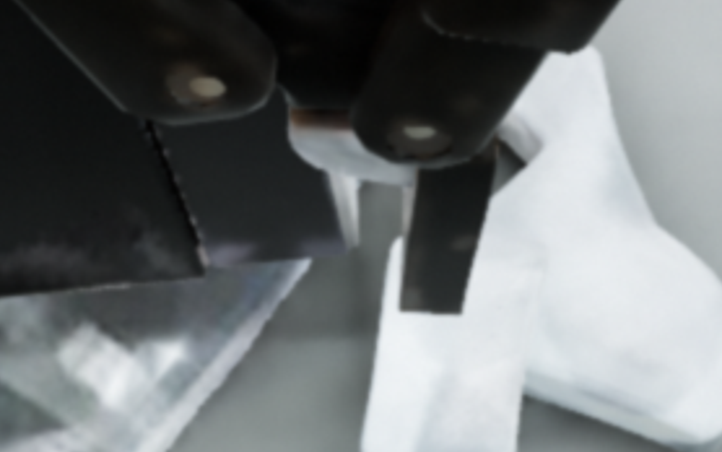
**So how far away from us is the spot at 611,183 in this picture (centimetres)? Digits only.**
25.6

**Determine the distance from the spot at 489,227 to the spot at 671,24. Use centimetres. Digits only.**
6.6

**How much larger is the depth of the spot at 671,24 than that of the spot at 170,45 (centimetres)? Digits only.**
17.8

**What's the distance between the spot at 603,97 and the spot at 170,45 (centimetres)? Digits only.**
16.0

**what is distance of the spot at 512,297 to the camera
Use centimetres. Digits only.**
23.7

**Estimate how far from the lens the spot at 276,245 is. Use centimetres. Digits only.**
23.9

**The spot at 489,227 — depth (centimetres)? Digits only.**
25.5

